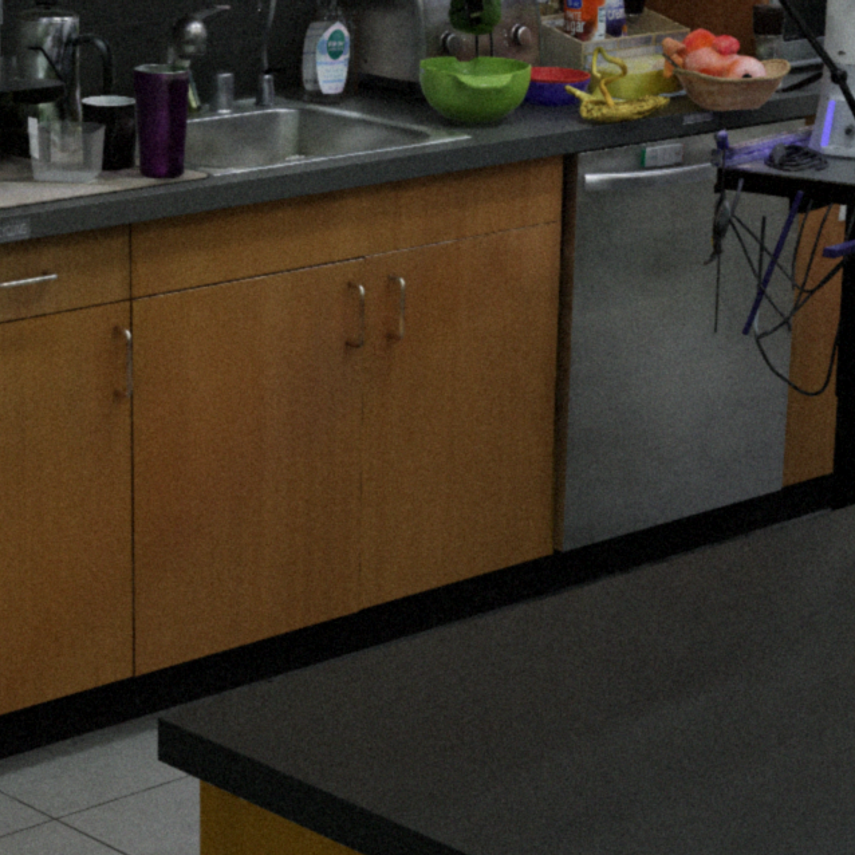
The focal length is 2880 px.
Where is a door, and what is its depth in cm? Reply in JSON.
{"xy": [19, 496], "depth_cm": 415.8}
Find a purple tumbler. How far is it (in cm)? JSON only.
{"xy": [166, 134], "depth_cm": 423.1}
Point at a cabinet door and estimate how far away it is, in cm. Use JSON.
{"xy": [291, 444], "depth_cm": 450.3}
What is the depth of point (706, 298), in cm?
508.1
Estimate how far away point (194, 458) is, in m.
4.371
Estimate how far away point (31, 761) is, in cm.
434.8
